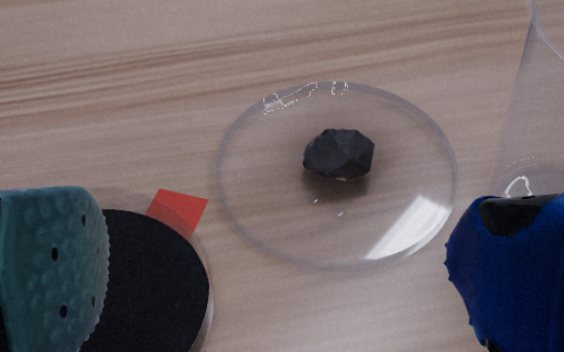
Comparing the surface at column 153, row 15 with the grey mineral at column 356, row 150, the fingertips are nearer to the grey mineral at column 356, row 150.
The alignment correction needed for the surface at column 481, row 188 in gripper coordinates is 8 centimeters to the right and 3 centimeters down.
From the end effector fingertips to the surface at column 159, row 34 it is 22 centimeters.
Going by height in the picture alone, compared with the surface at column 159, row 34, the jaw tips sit lower.
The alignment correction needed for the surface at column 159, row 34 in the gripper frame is 6 centimeters to the left and 2 centimeters up.
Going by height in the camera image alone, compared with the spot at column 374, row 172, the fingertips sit lower.
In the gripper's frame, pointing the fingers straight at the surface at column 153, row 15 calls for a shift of 6 centimeters to the left and 3 centimeters up.
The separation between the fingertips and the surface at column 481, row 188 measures 15 centimeters.
